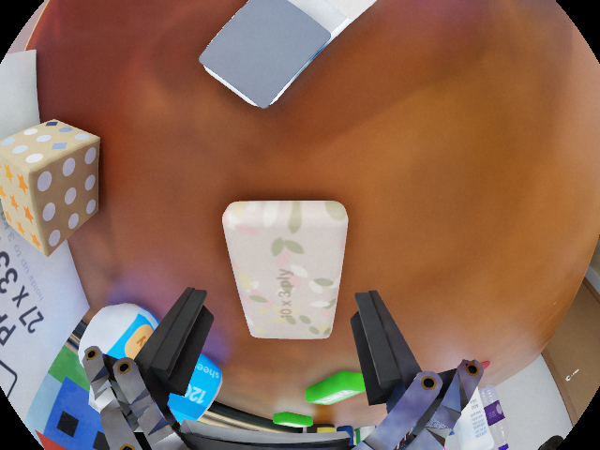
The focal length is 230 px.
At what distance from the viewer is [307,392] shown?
252 mm

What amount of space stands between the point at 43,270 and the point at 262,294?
196mm

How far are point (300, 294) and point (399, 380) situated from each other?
74mm

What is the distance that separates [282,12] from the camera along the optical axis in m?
0.060

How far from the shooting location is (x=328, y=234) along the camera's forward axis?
0.108 m

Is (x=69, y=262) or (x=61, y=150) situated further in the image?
(x=69, y=262)

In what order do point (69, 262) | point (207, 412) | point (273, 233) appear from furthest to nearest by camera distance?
point (207, 412), point (69, 262), point (273, 233)

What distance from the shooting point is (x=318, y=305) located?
0.135 metres

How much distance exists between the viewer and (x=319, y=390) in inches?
9.30

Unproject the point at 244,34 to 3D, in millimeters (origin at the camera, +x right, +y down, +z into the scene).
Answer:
(-20, -70, 64)

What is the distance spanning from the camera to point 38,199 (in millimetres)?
61

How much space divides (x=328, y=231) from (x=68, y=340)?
37.9 centimetres

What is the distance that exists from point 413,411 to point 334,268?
79 millimetres

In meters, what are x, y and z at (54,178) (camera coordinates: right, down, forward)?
(-0.122, -0.023, 0.069)

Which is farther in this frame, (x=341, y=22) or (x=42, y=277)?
(x=42, y=277)

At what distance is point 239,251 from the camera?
113mm

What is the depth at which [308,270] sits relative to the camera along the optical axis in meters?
0.119
